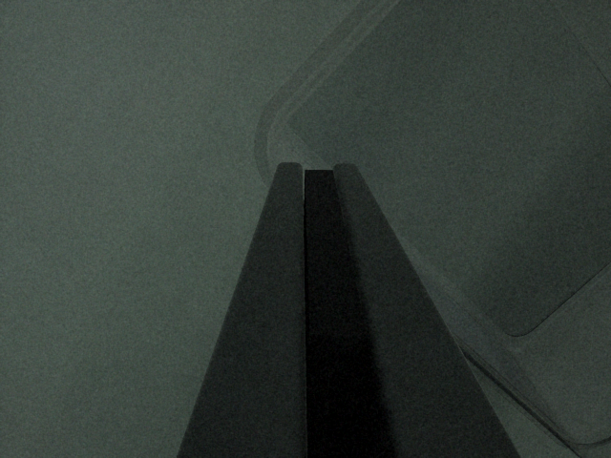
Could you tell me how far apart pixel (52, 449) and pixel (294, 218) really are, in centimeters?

24.5 centimeters

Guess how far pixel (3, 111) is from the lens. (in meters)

0.199 meters

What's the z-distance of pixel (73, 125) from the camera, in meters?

0.205 meters

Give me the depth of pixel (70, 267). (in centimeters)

22.5 centimeters

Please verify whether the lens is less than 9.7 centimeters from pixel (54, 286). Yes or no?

no

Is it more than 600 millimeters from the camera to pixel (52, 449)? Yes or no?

no

